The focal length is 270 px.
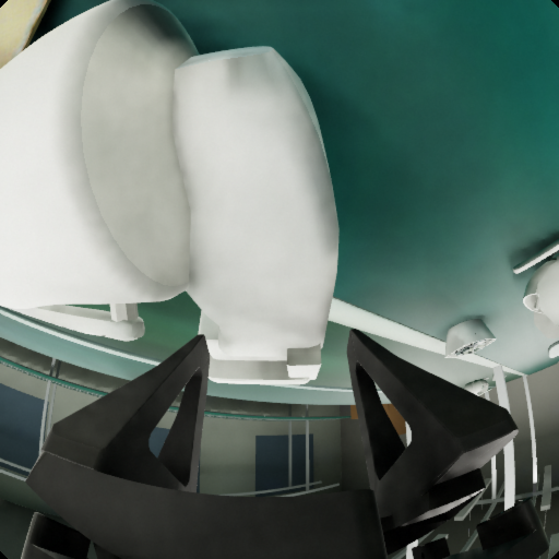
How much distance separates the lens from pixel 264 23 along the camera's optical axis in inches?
2.75

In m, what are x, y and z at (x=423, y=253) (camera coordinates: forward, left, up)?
(0.196, -0.116, 0.021)

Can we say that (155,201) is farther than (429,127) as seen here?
No

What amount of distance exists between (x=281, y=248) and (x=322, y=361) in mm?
493

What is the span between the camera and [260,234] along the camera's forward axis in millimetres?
64

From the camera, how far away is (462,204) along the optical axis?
0.484 feet

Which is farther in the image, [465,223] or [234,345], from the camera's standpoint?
[465,223]

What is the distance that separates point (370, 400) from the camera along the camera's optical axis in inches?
3.69

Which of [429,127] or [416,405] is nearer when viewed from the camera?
[416,405]

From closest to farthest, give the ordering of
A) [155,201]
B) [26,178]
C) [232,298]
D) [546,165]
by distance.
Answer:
[26,178], [155,201], [232,298], [546,165]

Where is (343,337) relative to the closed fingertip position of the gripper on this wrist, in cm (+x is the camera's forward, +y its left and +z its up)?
(27.9, -9.8, -6.1)

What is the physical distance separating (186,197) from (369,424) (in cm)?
9.7

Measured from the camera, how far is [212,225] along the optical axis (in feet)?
0.206

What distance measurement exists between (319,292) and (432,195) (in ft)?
0.397

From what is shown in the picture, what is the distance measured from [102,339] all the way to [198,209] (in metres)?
0.524

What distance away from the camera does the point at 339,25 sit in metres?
0.069

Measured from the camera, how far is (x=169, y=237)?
0.057m

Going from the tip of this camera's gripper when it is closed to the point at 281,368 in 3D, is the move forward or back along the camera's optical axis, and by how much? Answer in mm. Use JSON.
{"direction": "forward", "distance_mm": 21}

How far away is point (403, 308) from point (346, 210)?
0.176 m

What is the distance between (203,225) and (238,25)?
0.085 m

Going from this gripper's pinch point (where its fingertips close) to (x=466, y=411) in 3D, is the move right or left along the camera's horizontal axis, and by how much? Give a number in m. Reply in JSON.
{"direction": "right", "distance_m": 0.043}

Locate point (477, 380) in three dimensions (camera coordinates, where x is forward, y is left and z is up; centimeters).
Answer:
(117.4, -113.7, -58.0)

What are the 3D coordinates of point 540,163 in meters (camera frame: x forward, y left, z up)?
(0.105, -0.172, 0.077)

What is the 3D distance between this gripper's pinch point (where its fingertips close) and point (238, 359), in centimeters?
3.6

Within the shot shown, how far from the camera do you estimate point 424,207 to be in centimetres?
15.4

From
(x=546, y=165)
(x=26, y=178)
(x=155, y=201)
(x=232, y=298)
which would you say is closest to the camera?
(x=26, y=178)

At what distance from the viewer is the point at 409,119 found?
0.340 feet
